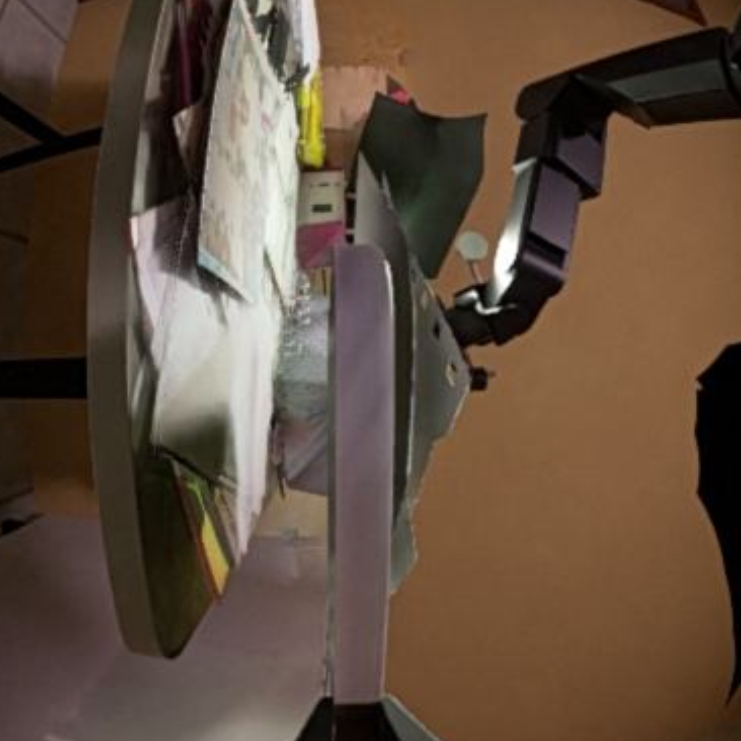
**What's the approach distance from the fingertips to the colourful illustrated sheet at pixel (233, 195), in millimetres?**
146 mm

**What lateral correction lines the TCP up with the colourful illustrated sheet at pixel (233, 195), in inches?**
2 in left

